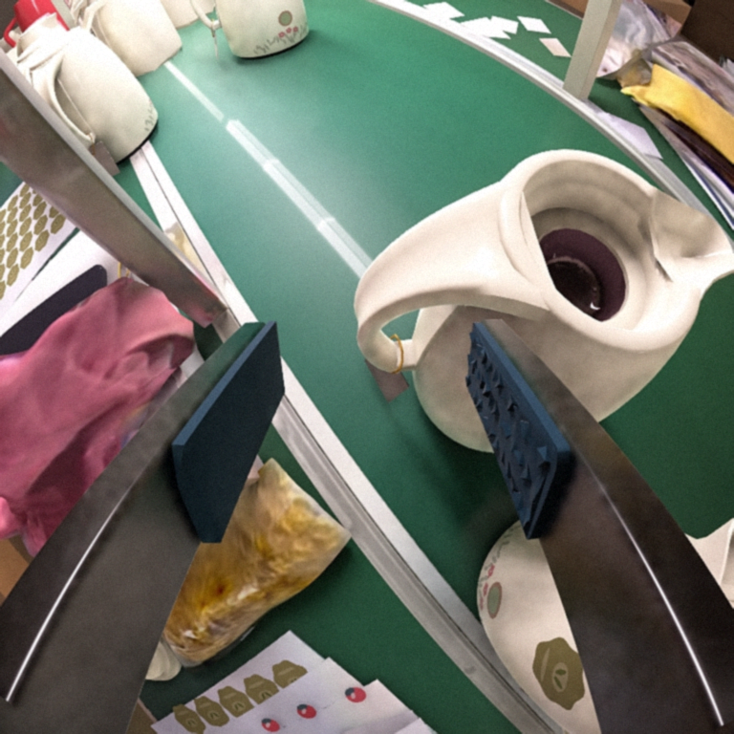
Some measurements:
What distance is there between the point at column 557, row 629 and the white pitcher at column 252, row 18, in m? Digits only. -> 0.743
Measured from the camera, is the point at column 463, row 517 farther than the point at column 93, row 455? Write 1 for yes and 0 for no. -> 1
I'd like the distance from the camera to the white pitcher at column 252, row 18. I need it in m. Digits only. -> 0.385
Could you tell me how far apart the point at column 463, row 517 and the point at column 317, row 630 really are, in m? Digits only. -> 0.158
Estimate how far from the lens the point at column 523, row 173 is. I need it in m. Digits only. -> 0.123
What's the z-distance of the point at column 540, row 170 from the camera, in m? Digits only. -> 0.124
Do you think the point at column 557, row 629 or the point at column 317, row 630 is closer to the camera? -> point at column 557, row 629
